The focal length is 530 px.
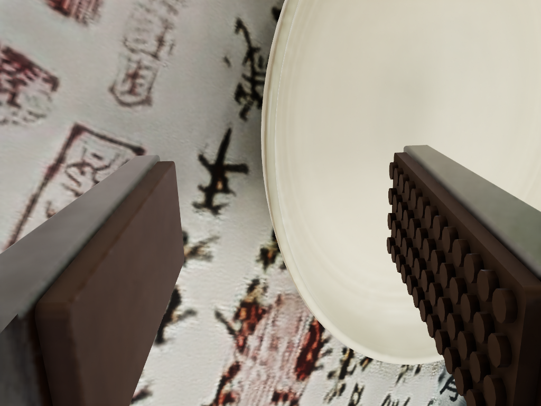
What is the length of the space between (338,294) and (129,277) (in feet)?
0.451

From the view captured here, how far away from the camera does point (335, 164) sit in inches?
7.37

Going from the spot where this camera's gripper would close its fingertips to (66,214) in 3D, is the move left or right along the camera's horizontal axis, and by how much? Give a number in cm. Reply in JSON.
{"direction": "left", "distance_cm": 2.8}

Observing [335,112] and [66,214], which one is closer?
[66,214]

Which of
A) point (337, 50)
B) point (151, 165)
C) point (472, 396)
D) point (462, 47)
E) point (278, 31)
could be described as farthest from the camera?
point (462, 47)

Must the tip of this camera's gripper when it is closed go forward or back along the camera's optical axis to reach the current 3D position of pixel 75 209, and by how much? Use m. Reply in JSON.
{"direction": "back", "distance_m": 0.031}

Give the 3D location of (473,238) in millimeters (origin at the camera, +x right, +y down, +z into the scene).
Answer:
(22, 4, 58)

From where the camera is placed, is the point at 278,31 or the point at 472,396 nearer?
the point at 472,396

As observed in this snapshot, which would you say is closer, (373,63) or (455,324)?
(455,324)

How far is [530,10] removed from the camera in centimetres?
22.6

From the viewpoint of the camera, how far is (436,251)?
2.70 inches

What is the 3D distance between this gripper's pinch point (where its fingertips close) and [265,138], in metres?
0.045

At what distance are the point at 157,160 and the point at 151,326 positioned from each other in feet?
0.108

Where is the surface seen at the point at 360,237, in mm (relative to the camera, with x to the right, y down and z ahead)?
(35, 13, 203)

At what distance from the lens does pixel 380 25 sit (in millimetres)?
183

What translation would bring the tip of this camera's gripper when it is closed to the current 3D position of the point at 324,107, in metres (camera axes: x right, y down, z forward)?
(0.016, -0.033, 0.079)

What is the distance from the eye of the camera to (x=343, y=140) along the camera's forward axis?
0.186 m

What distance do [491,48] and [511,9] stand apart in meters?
0.019

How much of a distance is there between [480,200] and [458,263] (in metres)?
0.010

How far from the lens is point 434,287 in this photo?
0.070 meters

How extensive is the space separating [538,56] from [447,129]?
0.064m

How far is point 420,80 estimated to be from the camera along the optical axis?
0.200 meters

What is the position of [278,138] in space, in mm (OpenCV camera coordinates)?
(2, -20, 164)

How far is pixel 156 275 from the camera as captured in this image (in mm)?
79

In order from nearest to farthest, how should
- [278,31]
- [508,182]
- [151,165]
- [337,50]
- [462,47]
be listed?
[151,165] → [278,31] → [337,50] → [462,47] → [508,182]

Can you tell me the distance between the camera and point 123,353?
6.2 cm
